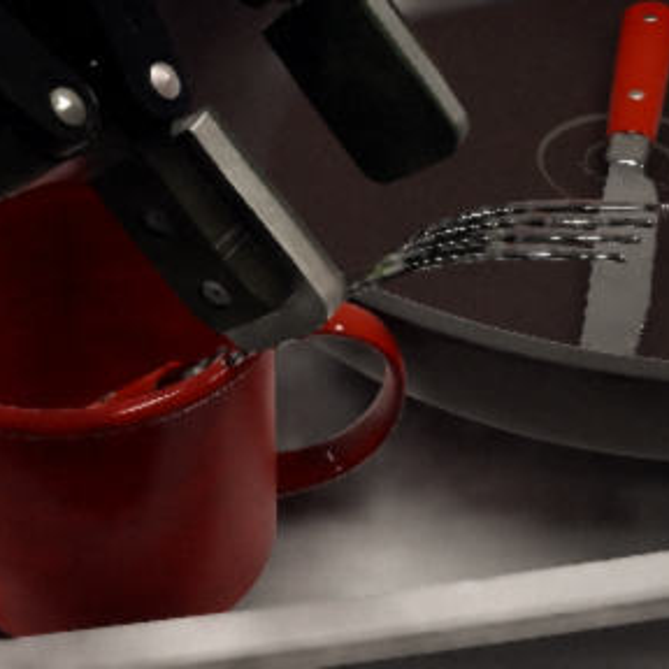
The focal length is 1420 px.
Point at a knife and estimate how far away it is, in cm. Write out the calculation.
Location: (626, 159)
Opposite edges: (611, 98), (661, 105)
Size in pixels = √((661 - 611)² + (105 - 98)²) = 50 px
Real size ≈ 1.5 cm
Distance from the camera = focal length × real size / size in pixels = 1420 × 1.5 / 50 = 42.6 cm
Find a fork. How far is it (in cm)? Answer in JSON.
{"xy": [428, 240], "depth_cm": 23.8}
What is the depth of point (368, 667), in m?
0.318
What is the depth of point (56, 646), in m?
0.290
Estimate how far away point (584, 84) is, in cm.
47.9
